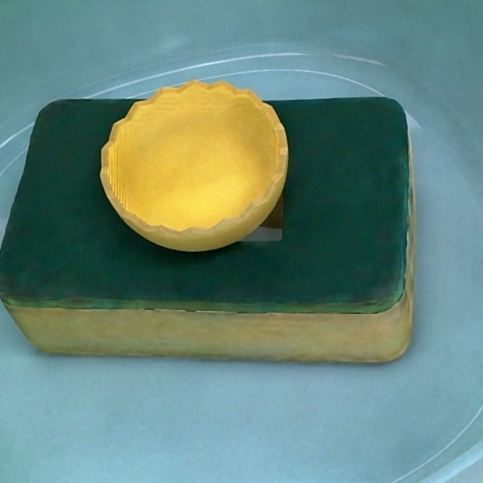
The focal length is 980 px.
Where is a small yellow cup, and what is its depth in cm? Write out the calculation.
Location: (192, 176)
Endpoints: (116, 211), (278, 119)
Apparent size = sqrt((278 - 116)^2 + (211 - 119)^2) = 186 px
Real size: about 4.8 cm
Distance from the camera = focal length * real size / apparent size = 980 * 4.8 / 186 = 25.3 cm
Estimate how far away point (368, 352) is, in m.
0.26
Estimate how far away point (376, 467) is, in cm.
25.1
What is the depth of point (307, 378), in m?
0.26
